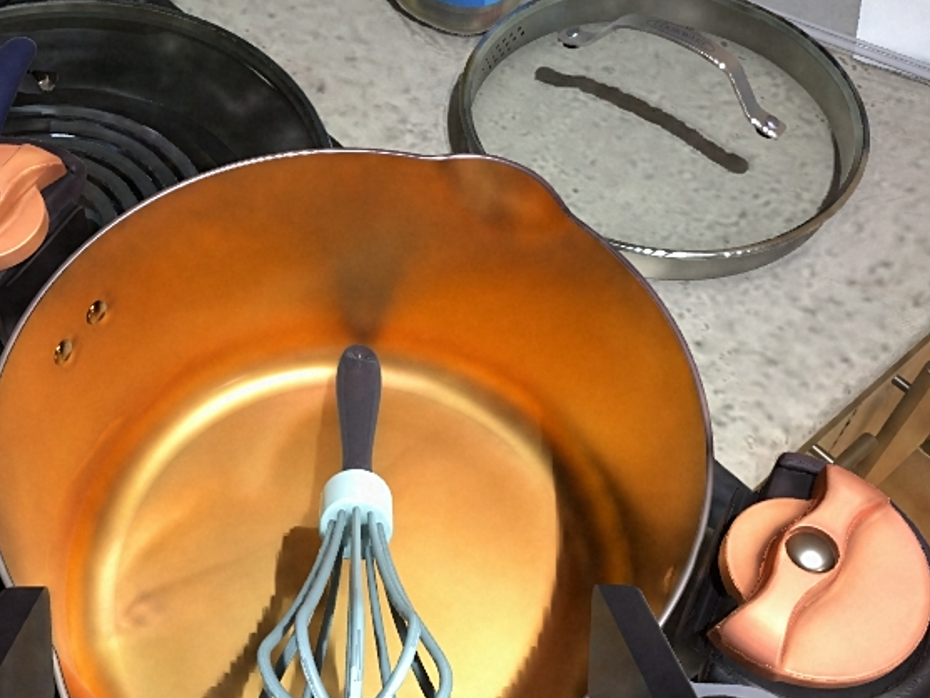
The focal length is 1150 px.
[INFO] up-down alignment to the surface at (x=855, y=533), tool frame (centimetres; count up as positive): -2.8
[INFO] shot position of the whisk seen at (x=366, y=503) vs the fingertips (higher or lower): higher
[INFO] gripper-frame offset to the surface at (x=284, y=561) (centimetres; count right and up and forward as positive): [-1.7, -9.8, 25.1]
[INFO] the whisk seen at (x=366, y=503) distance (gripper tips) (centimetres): 18.0
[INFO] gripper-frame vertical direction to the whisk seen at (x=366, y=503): down
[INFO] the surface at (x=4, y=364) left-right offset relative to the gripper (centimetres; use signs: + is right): -10.3
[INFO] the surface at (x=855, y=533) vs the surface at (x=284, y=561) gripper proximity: surface at (x=855, y=533)
